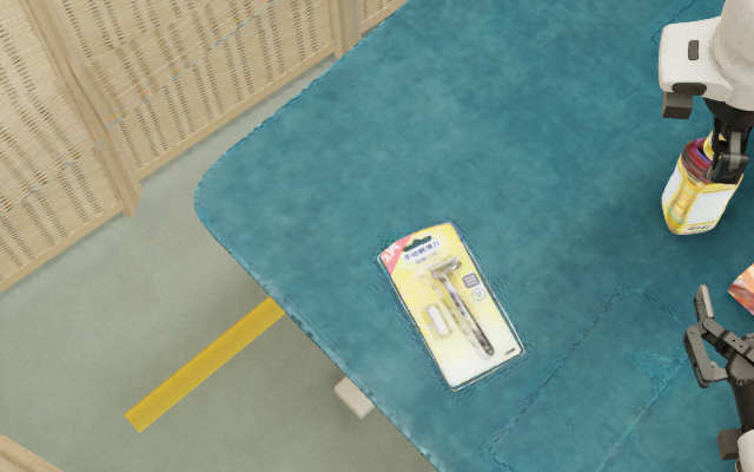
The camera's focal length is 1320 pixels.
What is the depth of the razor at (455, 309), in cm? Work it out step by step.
Physical size ≈ 19.6 cm
Opposite edges: (412, 233), (491, 373)
Size in pixels = √((491 − 412)² + (373 − 233)²) = 161 px
Distance from the camera = focal length × physical size ÷ size in pixels = 1320 × 19.6 ÷ 161 = 160.7 cm
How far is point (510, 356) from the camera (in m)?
1.543
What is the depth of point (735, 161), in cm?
129.7
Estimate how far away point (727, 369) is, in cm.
131.5
